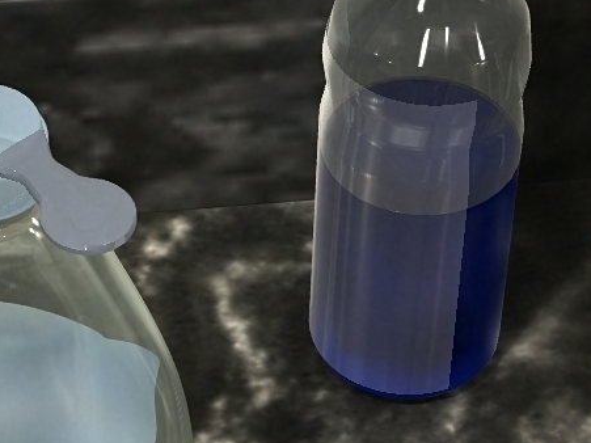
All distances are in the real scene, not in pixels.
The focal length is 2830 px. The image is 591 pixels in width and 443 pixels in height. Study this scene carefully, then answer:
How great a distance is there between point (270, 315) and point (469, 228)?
107 mm

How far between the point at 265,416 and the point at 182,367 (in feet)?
0.112

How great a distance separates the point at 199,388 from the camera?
92.6cm

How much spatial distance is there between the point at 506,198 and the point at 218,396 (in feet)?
0.398

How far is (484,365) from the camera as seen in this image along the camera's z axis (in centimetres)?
92.6

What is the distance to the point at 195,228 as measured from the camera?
97.8 centimetres

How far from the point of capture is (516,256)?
0.972 meters

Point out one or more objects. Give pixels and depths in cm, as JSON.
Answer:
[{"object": "bottle", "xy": [418, 262], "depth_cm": 87.2}]

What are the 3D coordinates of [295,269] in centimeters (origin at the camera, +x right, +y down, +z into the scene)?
(0.0, 1.6, 96.5)

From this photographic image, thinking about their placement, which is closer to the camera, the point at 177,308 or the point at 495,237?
the point at 495,237

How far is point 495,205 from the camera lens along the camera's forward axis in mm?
870

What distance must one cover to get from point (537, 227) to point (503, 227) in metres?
0.100

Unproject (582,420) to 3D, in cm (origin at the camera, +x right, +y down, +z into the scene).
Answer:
(9.3, 6.5, 92.1)

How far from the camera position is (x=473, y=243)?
2.869 feet

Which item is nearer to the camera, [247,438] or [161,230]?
[247,438]

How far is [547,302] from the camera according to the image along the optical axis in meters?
0.958

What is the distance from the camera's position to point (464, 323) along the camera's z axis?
90.0cm
